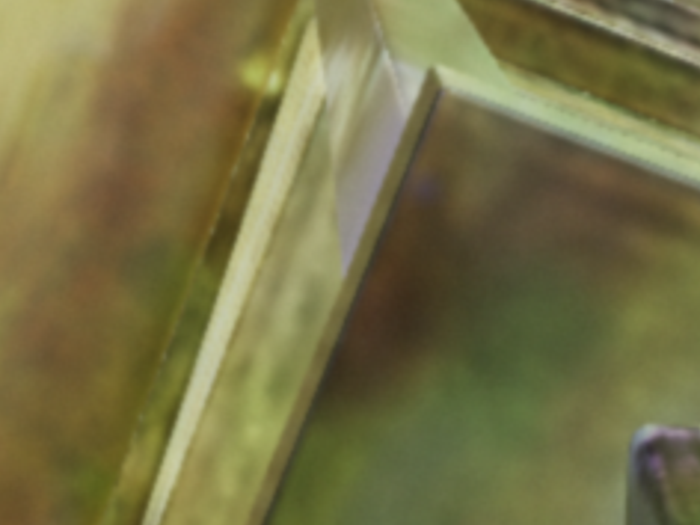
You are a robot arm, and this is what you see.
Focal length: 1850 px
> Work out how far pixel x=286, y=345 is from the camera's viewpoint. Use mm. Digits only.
549
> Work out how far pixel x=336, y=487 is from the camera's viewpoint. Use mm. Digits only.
203
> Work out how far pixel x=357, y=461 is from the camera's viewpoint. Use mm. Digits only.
202
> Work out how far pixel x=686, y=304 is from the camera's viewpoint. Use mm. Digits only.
199
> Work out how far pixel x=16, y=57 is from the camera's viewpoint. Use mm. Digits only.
946
